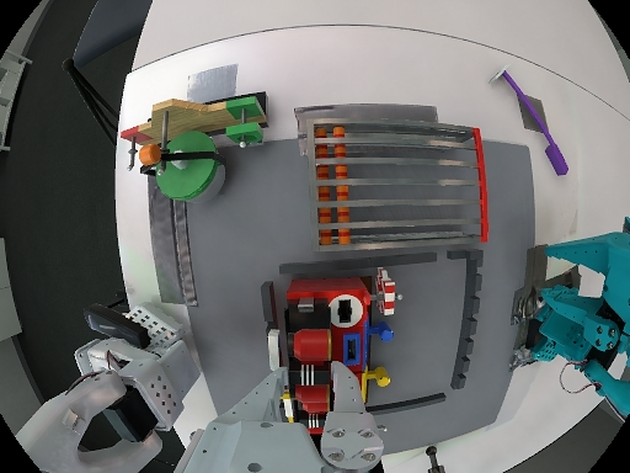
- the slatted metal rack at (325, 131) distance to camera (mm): 170
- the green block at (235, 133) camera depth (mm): 162
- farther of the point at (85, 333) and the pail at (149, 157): point at (85, 333)
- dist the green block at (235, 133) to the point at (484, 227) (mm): 198
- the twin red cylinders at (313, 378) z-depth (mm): 132
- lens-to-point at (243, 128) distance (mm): 161
